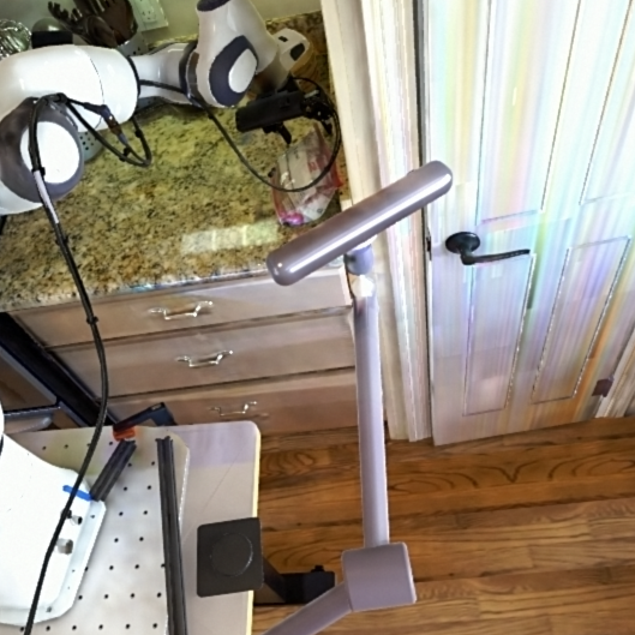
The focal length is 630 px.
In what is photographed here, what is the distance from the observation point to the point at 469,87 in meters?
0.883

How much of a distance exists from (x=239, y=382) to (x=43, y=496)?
74.8 centimetres

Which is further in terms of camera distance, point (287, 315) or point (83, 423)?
point (83, 423)

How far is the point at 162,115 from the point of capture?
4.908 feet

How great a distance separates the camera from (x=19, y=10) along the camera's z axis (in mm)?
1424

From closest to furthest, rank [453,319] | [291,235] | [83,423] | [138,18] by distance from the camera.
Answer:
[291,235] < [453,319] < [138,18] < [83,423]

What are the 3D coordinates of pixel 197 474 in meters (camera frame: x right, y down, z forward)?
(-0.185, 0.242, 0.961)

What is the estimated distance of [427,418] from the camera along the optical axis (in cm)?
179.4

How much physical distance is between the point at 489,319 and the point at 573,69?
1.942 feet

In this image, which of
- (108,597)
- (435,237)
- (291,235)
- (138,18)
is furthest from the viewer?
(138,18)

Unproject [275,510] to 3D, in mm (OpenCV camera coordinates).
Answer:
(-124, 569, 1844)

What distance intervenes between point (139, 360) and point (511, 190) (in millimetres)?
893

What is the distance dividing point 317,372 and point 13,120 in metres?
0.985

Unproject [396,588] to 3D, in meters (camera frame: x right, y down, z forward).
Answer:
(0.057, 0.195, 0.450)

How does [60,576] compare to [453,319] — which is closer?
[60,576]

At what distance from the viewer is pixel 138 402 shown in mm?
1615

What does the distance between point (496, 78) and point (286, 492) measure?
1353mm

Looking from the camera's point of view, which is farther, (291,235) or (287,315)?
(287,315)

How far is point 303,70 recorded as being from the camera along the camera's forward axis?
1.386 m

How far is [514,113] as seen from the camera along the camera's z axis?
36.52 inches

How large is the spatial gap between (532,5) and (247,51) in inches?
17.12

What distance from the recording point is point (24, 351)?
55.24 inches

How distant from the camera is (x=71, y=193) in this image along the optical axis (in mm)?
1386
